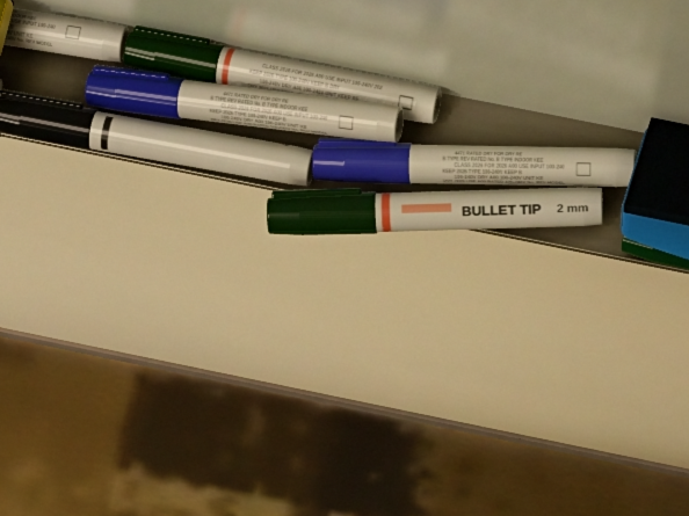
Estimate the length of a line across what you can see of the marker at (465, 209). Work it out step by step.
True size ≈ 9.6 cm
Edge pixels: (375, 212), (602, 206)
Size in the image = √((602 - 375)² + (212 - 206)²) = 227 px
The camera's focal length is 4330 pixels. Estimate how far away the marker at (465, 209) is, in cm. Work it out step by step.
Depth = focal length · true size / size in the image = 4330 · 9.6 / 227 = 183.1 cm
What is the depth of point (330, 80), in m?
1.85
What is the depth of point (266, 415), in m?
2.67
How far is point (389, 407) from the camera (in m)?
2.65
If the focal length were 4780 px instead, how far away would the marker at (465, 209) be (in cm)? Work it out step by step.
Depth = focal length · true size / size in the image = 4780 · 9.6 / 227 = 202.1 cm
